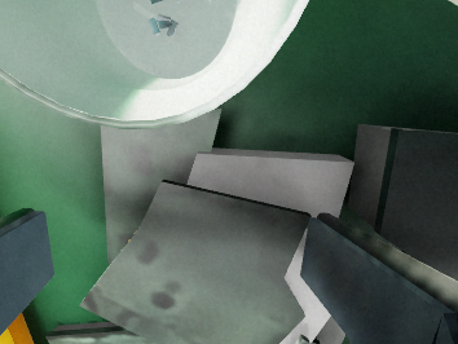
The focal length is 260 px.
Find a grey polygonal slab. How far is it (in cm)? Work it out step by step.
Position in the image: (219, 305)
Opposite edges: (136, 231), (305, 314)
Size in the image = √((305 - 136)² + (314 - 231)²) = 188 px
Actual size ≈ 7.3 cm
Distance from the camera = focal length × actual size / size in the image = 260 × 7.3 / 188 = 10.1 cm
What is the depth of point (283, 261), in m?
0.091
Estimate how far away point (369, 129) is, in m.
0.079
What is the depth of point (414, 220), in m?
0.073
